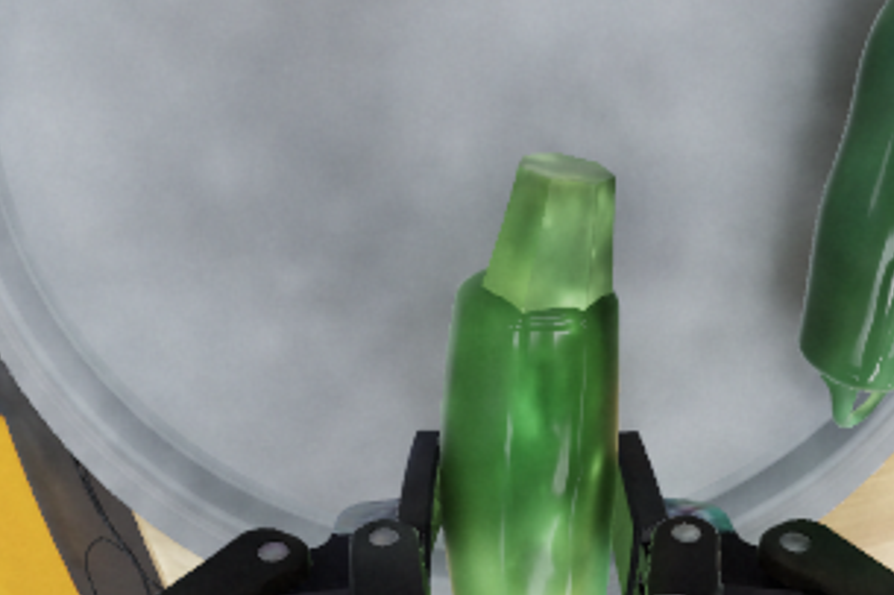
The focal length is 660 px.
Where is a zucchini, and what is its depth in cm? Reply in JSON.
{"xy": [517, 452], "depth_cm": 11.4}
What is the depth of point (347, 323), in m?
0.163
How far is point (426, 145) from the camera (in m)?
0.154
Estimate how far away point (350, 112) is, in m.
0.151
